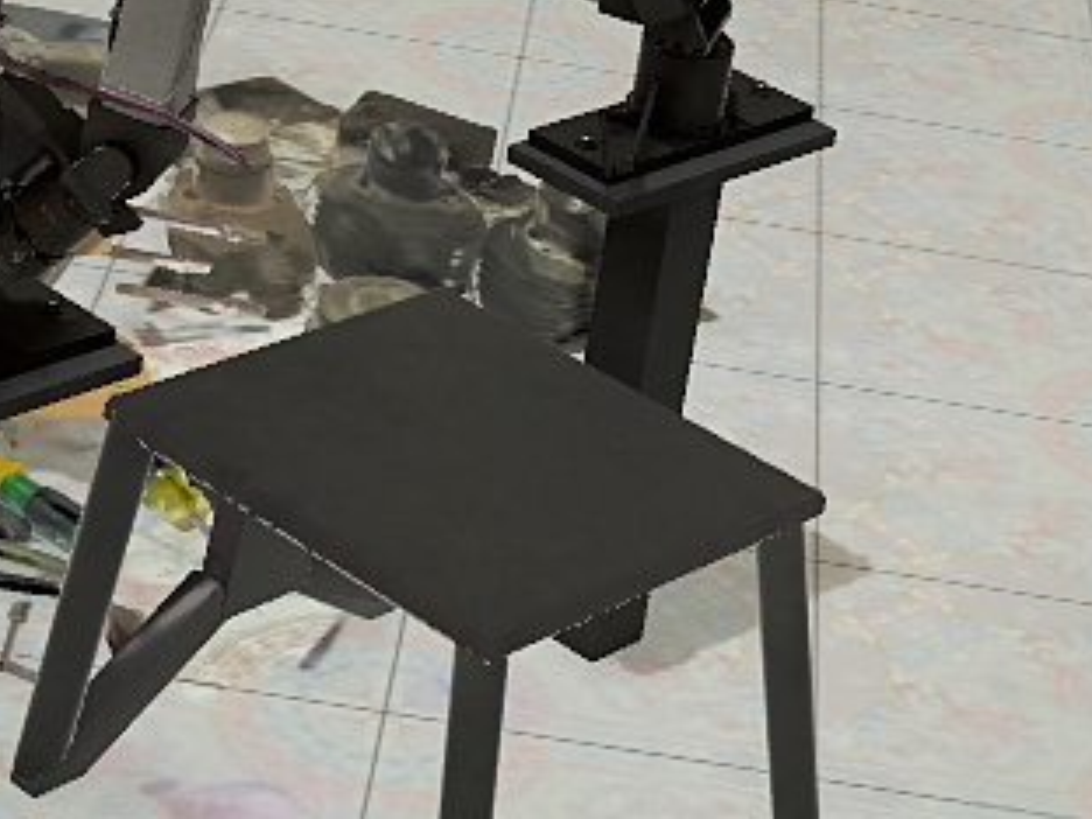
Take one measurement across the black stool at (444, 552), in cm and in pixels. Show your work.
Physical size ≈ 44.6 cm
Opposite edges: (77, 534), (807, 571)
Size in the image = sqrt((807 - 77)^2 + (571 - 534)^2) = 731 px
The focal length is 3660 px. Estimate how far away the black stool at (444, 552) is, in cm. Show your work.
Distance = focal length * physical size / size in the image = 3660 * 44.6 / 731 = 223.3 cm
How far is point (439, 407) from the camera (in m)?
2.257
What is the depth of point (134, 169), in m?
2.497
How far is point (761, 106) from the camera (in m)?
2.480
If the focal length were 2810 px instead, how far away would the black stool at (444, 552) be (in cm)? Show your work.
Distance = focal length * physical size / size in the image = 2810 * 44.6 / 731 = 171.4 cm
